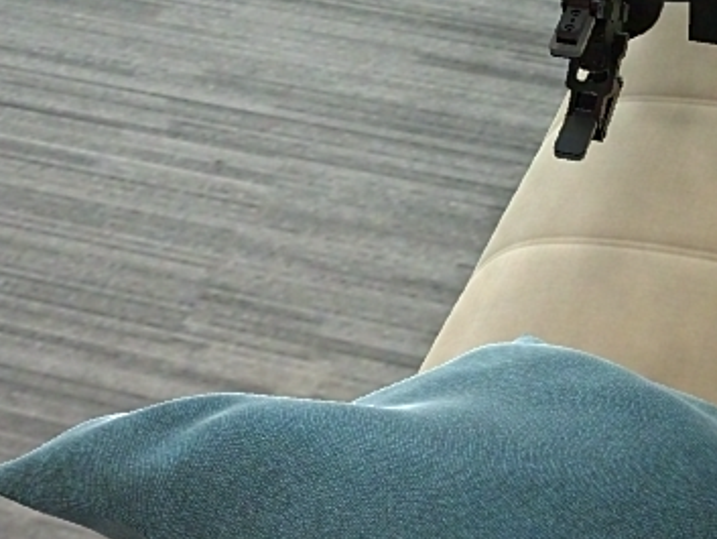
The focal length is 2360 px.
- What's the depth of the point at (431, 446) in this frame (metres)? Round it.
- ~1.2 meters.
- Could you work out the distance between the point at (630, 517) and the point at (271, 513) (metres)? Round it.
- ~0.2 meters.
- How far is the point at (271, 513) from where the picture was taken (metres)? Round it.
- ~1.2 meters.
